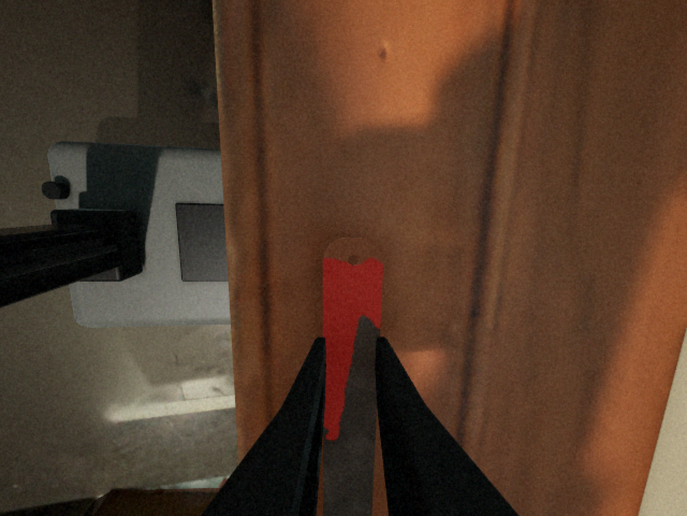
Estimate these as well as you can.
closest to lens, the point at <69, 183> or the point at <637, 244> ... The point at <637, 244>
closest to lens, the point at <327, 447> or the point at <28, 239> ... The point at <327, 447>
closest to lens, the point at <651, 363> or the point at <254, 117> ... The point at <254, 117>
